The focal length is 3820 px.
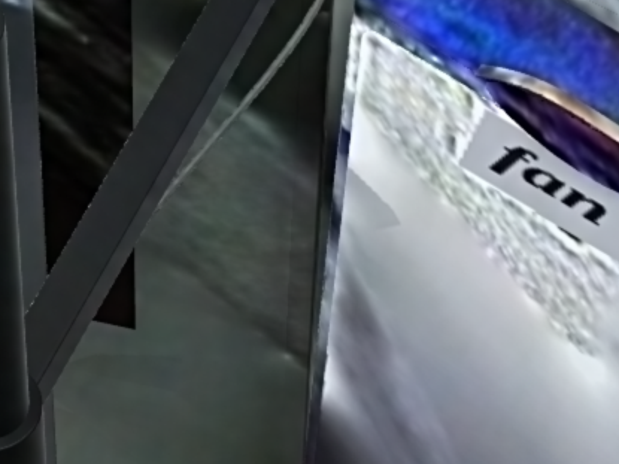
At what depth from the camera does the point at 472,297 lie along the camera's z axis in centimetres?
225.3

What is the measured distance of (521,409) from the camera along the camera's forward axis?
2282 millimetres

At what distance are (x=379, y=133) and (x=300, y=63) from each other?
22.5cm

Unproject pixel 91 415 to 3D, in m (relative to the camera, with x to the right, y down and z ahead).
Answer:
(-0.164, 0.138, 2.869)

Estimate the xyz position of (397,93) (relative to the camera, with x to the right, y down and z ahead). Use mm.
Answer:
(51, -80, 2195)

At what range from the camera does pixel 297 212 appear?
2579 millimetres

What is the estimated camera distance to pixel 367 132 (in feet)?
7.31

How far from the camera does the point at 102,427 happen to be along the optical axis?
288.0 cm

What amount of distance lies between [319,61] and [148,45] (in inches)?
4.50

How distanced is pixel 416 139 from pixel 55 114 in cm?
41.1

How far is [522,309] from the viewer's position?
87.92 inches

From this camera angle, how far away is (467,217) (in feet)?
7.28

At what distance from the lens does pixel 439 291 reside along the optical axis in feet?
7.44

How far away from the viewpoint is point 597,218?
2156 mm

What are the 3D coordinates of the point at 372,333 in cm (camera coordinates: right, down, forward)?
(3.8, 6.2, 232.4)
